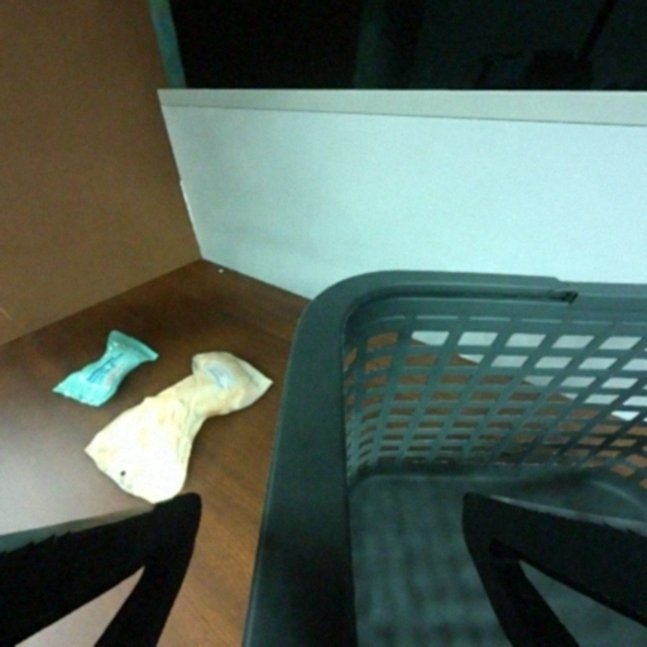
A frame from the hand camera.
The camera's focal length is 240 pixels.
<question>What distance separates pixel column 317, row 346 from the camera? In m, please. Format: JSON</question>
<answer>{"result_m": 0.104}</answer>
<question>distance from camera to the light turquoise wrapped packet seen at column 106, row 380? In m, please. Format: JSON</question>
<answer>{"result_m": 0.369}</answer>
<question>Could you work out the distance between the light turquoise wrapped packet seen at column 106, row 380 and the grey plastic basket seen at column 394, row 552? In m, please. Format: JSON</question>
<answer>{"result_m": 0.445}</answer>
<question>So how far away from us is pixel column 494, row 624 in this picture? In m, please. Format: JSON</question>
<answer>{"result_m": 0.210}</answer>
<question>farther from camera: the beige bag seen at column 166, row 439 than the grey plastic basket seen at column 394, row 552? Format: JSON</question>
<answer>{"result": true}</answer>
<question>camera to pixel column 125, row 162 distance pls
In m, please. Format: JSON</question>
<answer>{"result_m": 0.510}</answer>
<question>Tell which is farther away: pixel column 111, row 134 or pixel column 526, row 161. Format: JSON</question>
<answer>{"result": "pixel column 111, row 134"}</answer>
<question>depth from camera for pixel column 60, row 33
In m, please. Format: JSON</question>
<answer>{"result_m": 0.379}</answer>
